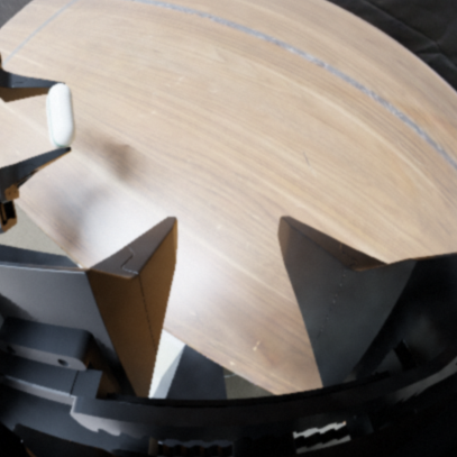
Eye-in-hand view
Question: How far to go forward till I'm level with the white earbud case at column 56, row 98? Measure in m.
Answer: 0.11 metres forward.

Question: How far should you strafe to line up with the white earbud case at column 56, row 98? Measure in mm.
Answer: 135 millimetres left or so.

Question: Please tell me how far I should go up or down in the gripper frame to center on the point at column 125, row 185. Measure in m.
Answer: The gripper should go 0.05 metres down.

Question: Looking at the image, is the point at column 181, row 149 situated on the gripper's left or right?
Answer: Left, judging by the image.

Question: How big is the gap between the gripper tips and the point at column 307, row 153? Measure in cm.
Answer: approx 26 centimetres

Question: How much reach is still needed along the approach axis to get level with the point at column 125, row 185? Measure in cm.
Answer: About 20 centimetres, forward only.

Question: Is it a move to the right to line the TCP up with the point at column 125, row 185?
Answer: no

